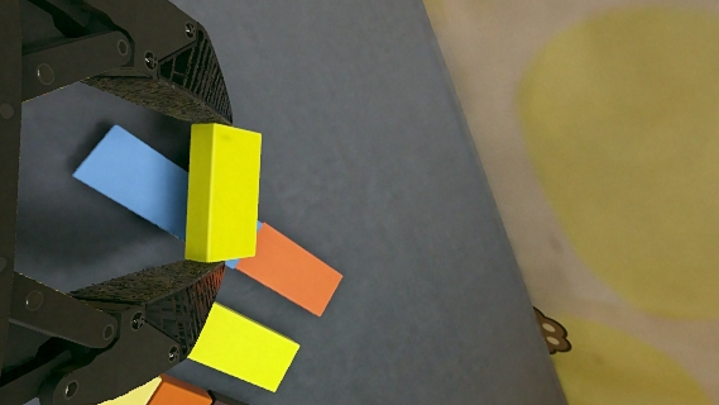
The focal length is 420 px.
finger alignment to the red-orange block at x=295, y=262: right: 0.7 inches; down: 1.5 inches
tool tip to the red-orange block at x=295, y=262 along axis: 1.9 inches
